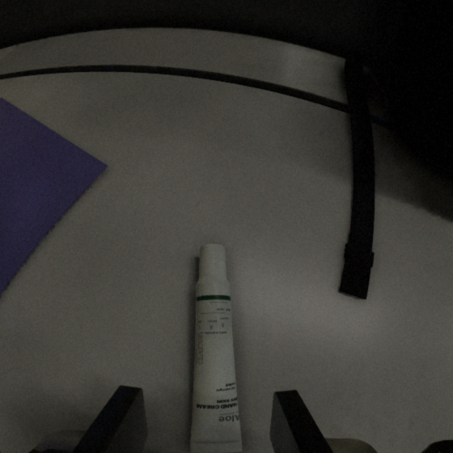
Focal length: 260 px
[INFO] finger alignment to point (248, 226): right: 28mm and up: 73mm
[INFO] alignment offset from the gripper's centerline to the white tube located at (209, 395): left: 2mm and down: 33mm
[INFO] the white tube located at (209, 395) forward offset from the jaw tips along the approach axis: 65mm
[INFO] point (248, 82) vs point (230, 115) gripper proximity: point (230, 115)
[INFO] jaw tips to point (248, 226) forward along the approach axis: 126mm
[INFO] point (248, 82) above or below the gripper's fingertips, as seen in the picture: above
